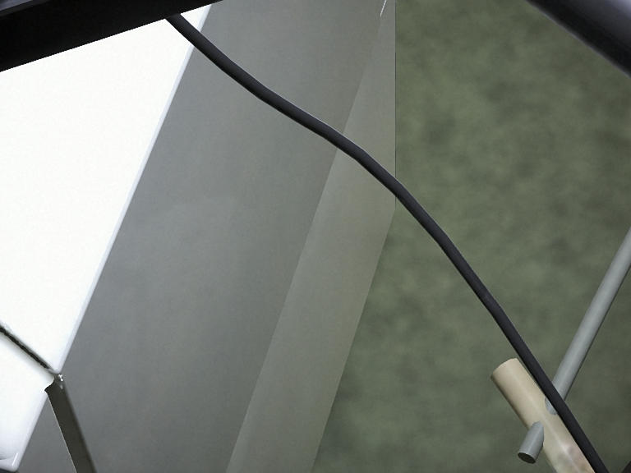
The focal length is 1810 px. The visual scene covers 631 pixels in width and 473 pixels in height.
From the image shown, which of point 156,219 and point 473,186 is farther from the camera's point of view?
point 473,186

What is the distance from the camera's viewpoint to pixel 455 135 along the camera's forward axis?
1964 millimetres

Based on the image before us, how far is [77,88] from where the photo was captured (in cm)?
91.9

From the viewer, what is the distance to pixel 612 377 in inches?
71.12

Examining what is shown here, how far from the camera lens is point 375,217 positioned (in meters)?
1.760

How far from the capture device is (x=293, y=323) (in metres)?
1.464

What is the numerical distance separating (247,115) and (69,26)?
0.649 metres

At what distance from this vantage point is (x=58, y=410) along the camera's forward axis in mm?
911

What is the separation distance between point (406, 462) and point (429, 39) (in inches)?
20.40

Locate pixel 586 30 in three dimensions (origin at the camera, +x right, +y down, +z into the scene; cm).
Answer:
(7.2, -5.4, 47.8)

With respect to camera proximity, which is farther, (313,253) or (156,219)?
(313,253)

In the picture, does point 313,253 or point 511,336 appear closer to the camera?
point 511,336

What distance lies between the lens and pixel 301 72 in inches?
49.43

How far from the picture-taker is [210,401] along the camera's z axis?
1210 millimetres

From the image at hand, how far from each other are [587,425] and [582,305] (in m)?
0.135

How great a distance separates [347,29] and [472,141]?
23.47 inches

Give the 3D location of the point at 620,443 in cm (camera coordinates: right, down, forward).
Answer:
(29.8, 20.2, 176.9)

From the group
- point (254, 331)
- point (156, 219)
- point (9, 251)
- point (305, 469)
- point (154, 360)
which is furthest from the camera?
point (305, 469)

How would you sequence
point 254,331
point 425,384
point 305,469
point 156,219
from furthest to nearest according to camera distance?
1. point 425,384
2. point 305,469
3. point 254,331
4. point 156,219

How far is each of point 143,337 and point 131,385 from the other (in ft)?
0.089

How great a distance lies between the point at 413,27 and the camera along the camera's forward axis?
2042 millimetres

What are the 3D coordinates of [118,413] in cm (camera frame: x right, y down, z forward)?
(-10.8, 9.7, 99.1)

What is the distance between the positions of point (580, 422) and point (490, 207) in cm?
26.3
